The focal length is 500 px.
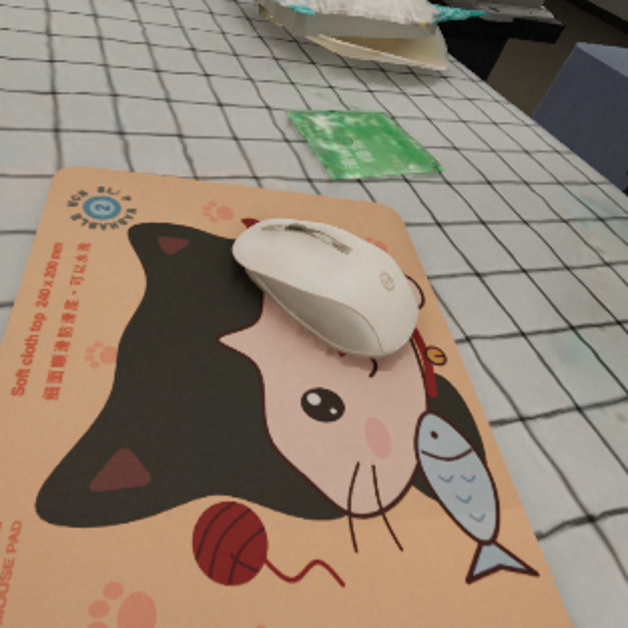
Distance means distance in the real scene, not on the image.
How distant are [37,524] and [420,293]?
21.0 centimetres

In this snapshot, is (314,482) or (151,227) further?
(151,227)

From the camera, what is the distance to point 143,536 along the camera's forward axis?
156 millimetres

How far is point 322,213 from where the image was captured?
306mm

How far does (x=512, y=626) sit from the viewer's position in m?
0.175

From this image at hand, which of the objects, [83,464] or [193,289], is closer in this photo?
[83,464]

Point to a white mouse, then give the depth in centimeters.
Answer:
(332, 293), 22.2 centimeters

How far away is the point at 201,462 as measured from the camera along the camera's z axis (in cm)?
17.9

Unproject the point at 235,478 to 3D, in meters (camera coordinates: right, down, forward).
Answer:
(-0.029, 0.060, 0.179)

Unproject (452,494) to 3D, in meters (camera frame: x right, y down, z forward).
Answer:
(0.053, 0.071, 0.202)

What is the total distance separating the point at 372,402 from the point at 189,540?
0.316 feet

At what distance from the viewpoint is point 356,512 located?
0.606 ft

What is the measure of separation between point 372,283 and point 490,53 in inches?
26.98

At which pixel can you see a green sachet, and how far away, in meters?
(386, 143), 0.390 meters

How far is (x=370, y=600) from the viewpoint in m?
0.166

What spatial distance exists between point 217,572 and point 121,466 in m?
0.048

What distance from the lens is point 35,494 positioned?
0.154 metres

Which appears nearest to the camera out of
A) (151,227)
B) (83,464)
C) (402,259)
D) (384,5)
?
(83,464)

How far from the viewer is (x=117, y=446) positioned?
0.173 metres
